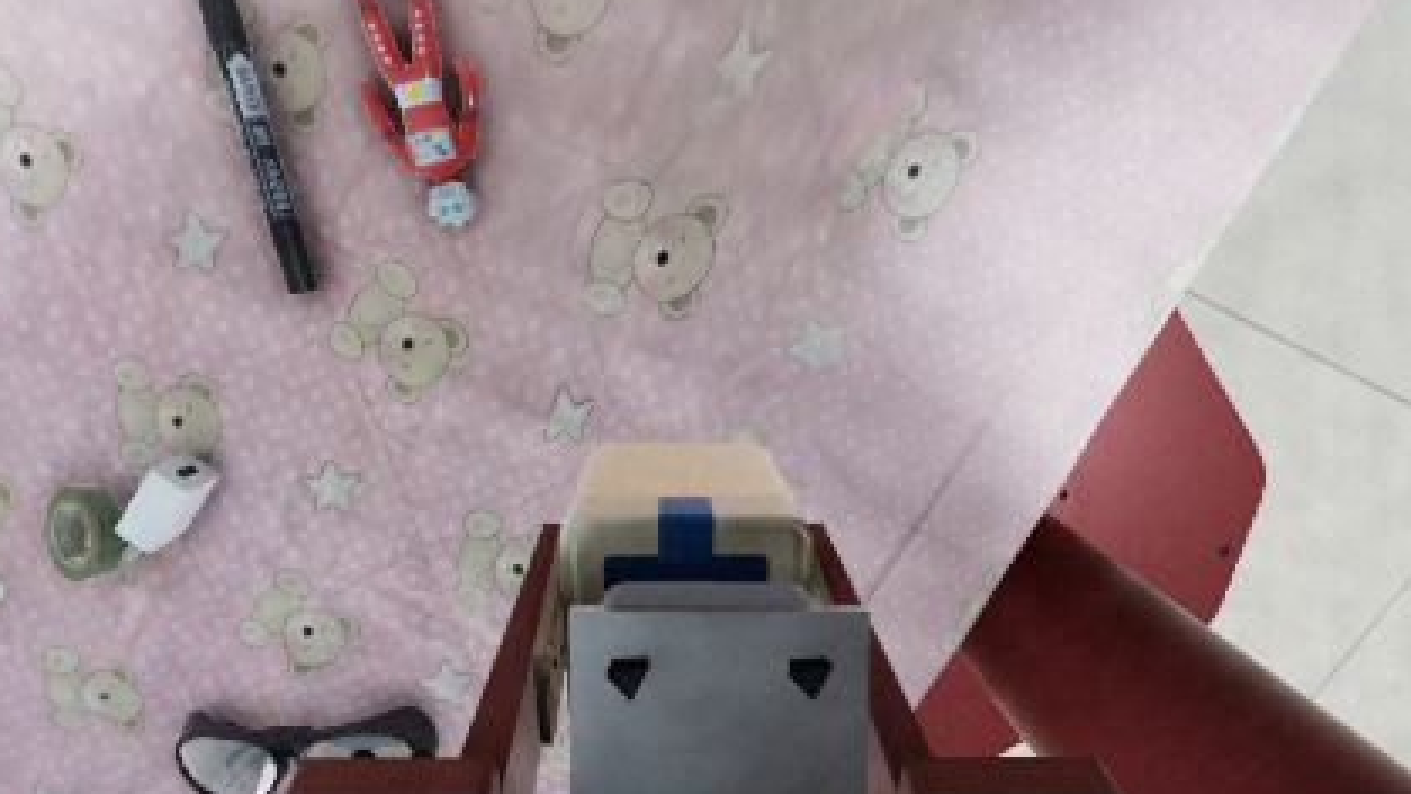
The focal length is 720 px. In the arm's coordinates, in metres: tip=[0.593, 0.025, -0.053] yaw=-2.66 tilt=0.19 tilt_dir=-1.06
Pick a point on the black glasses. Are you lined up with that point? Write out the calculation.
Black glasses: at (221, 775)
Going straight down, the gripper lands at: (682, 556)
Gap right in the picture ≈ -0.252 m
Gap up in the picture ≈ -0.219 m
Picture right, in the arm's axes = (cos(yaw), sin(yaw)) = (cos(-2.66), sin(-2.66)) = (-0.886, -0.463)
Picture up, in the arm's axes = (-sin(yaw), cos(yaw)) = (0.463, -0.886)
Move = gap right × picture right + gap up × picture up = -0.252 × (-0.886, -0.463) + (-0.219) × (0.463, -0.886) = (0.122, 0.311) m
Target = tip + move = (0.593, 0.025) + (0.122, 0.311) = (0.715, 0.336) m
Distance to move = √(0.122² + 0.311²) = 0.334 m
Lined up (within 0.02 m)? 0.334 ≥ 0.02, so no
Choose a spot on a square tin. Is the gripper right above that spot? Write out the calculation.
Square tin: at (626, 464)
Going straight down, the gripper lands at: (682, 556)
Gap right in the picture ≈ -0.013 m
Gap up in the picture ≈ 0.021 m
Picture right, in the arm's axes = (cos(yaw), sin(yaw)) = (cos(-2.66), sin(-2.66)) = (-0.886, -0.463)
Picture up, in the arm's axes = (-sin(yaw), cos(yaw)) = (0.463, -0.886)
Move = gap right × picture right + gap up × picture up = -0.013 × (-0.886, -0.463) + 0.021 × (0.463, -0.886) = (0.021, -0.013) m
Target = tip + move = (0.593, 0.025) + (0.021, -0.013) = (0.614, 0.012) m
Distance to move = √(0.021² + (-0.013)²) = 0.025 m
Lined up (within 0.02 m)? 0.025 ≥ 0.02, so no
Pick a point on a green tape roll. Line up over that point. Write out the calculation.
Green tape roll: at (72, 559)
Going straight down, the gripper lands at: (682, 556)
Gap right in the picture ≈ -0.302 m
Gap up in the picture ≈ -0.086 m
Picture right, in the arm's axes = (cos(yaw), sin(yaw)) = (cos(-2.66), sin(-2.66)) = (-0.886, -0.463)
Picture up, in the arm's axes = (-sin(yaw), cos(yaw)) = (0.463, -0.886)
Move = gap right × picture right + gap up × picture up = -0.302 × (-0.886, -0.463) + (-0.086) × (0.463, -0.886) = (0.228, 0.216) m
Target = tip + move = (0.593, 0.025) + (0.228, 0.216) = (0.821, 0.241) m
Distance to move = √(0.228² + 0.216²) = 0.314 m
Lined up to begin with (within 0.02 m)? 0.314 ≥ 0.02, so no
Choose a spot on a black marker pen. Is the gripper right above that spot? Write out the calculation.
Black marker pen: at (278, 201)
Going straight down, the gripper lands at: (682, 556)
Gap right in the picture ≈ -0.176 m
Gap up in the picture ≈ 0.086 m
Picture right, in the arm's axes = (cos(yaw), sin(yaw)) = (cos(-2.66), sin(-2.66)) = (-0.886, -0.463)
Picture up, in the arm's axes = (-sin(yaw), cos(yaw)) = (0.463, -0.886)
Move = gap right × picture right + gap up × picture up = -0.176 × (-0.886, -0.463) + 0.086 × (0.463, -0.886) = (0.196, 0.005) m
Target = tip + move = (0.593, 0.025) + (0.196, 0.005) = (0.789, 0.030) m
Distance to move = √(0.196² + 0.005²) = 0.196 m
Lined up (within 0.02 m)? 0.196 ≥ 0.02, so no
